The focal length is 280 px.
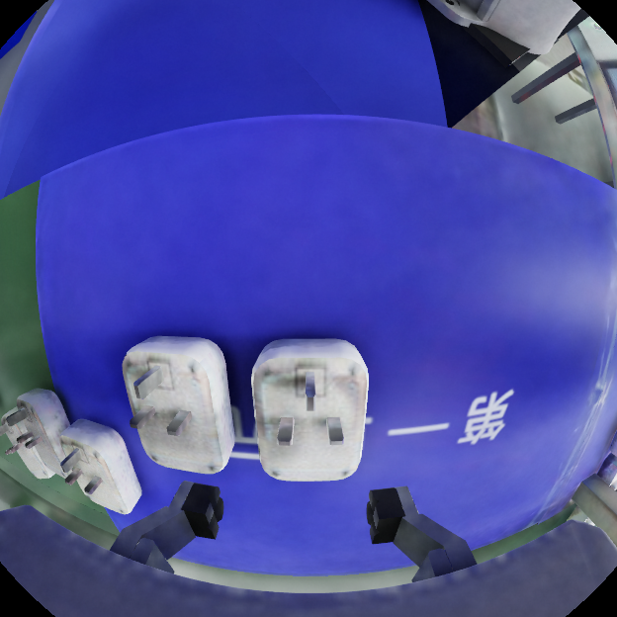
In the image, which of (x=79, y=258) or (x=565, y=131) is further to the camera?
(x=565, y=131)

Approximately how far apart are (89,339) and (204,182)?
0.441ft

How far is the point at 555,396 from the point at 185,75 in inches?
15.15

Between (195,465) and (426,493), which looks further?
(426,493)

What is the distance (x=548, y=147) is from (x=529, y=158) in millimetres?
1317

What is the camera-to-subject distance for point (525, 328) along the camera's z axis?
151 millimetres

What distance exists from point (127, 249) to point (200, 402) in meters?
0.102

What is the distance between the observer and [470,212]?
0.138 meters

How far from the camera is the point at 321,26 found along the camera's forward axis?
0.126 meters

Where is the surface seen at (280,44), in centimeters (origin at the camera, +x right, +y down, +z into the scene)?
(-2.0, -18.2, 13.0)

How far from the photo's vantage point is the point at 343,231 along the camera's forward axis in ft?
0.463

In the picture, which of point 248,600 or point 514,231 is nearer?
point 248,600

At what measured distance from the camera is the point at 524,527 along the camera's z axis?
0.202m

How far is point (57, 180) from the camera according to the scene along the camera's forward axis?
13.1 cm

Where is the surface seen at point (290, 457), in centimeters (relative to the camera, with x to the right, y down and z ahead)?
(-1.0, 7.8, 13.0)

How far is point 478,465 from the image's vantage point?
0.565ft

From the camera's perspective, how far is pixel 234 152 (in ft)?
0.435
